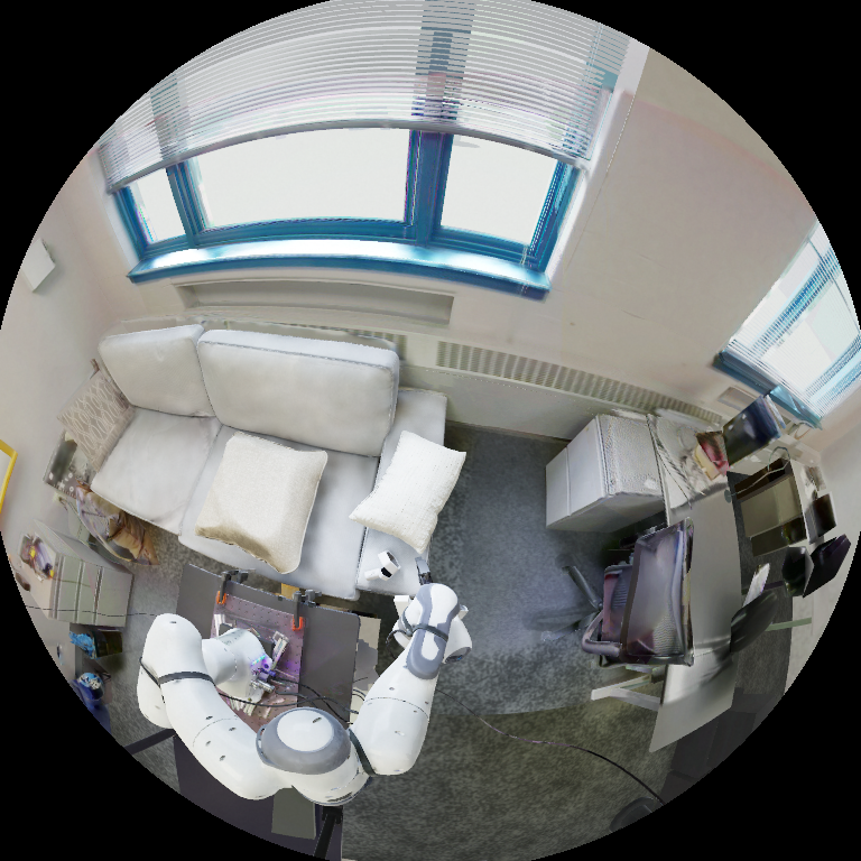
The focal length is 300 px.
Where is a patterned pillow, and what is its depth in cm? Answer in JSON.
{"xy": [96, 398], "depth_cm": 98.7}
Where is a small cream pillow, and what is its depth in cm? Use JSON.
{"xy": [405, 517], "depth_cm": 98.5}
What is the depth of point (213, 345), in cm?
102.2
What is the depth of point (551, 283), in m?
0.98
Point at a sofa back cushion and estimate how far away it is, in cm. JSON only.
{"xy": [353, 398], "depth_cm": 111.6}
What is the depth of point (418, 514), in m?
0.99
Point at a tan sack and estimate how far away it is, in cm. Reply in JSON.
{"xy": [129, 533], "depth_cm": 104.4}
